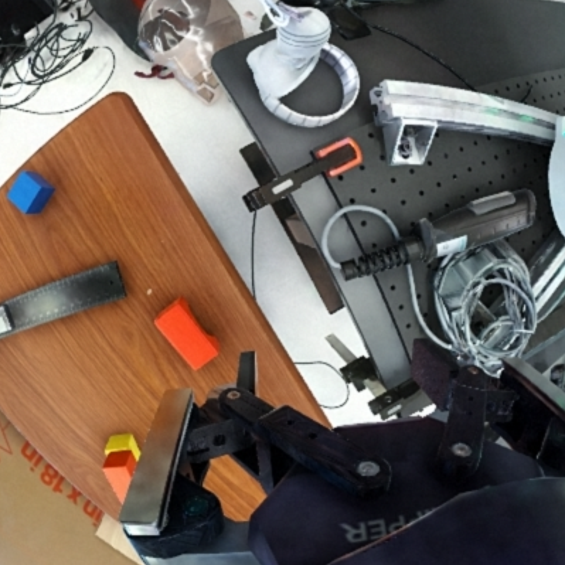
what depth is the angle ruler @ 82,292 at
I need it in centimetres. 27.5 centimetres
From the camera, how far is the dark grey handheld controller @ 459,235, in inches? 11.9 inches
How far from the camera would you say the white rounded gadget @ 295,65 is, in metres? 0.235 metres
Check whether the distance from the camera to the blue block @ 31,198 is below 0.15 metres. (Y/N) N
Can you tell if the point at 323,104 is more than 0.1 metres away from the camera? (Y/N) Y
